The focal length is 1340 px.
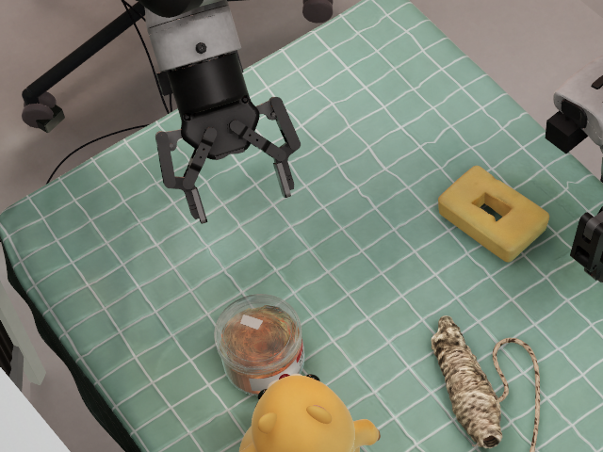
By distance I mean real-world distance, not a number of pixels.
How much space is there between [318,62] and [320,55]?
0.013m

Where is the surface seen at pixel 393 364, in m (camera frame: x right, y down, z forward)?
(0.097, 0.147, 1.423)

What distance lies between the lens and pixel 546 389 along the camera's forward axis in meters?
1.392

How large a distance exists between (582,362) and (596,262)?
0.761 ft

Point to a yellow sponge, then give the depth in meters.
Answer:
(468,214), 1.488 meters

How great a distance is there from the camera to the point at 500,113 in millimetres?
1603

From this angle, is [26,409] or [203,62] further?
[203,62]

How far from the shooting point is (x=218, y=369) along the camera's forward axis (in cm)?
144.0

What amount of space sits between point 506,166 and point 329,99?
236mm

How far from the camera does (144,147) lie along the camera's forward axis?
162.4 cm

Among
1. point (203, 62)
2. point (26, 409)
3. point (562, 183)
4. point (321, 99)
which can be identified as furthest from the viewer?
point (321, 99)

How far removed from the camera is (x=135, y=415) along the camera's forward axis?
1.418m

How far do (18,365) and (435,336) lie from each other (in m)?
0.959

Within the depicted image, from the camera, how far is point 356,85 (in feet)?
5.409

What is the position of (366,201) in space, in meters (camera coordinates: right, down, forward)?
(0.076, -0.029, 1.549)

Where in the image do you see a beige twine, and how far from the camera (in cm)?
(505,382), 139.2 cm

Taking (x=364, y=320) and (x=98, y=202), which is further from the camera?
(x=98, y=202)

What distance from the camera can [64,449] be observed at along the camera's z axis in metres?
0.226

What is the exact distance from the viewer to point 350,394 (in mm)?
1410
